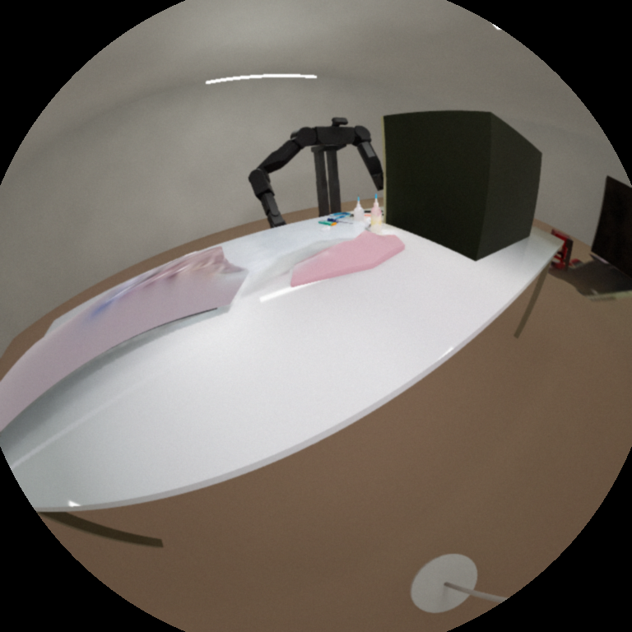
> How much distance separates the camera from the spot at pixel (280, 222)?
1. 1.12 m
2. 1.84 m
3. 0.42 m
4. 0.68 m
1. 1.12 m
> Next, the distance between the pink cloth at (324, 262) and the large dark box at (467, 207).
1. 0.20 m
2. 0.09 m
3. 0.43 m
3. 0.43 m
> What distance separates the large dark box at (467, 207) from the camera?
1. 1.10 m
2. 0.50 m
2. 0.50 m
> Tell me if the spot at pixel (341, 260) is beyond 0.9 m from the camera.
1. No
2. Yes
1. No
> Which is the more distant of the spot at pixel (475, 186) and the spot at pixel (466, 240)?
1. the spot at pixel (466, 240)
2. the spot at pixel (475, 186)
1. the spot at pixel (466, 240)
